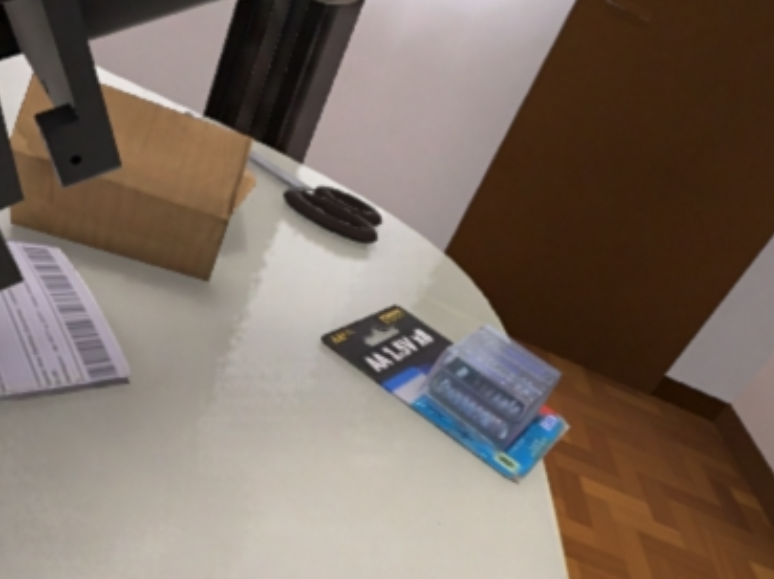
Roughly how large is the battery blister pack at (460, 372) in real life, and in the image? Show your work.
Physical size ≈ 12.5 cm
Edge pixels: (377, 311), (555, 442)
Apparent size = √((555 - 377)² + (442 - 311)²) = 221 px
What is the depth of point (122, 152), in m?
0.325
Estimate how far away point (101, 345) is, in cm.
29.6
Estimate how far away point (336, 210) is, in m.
0.529
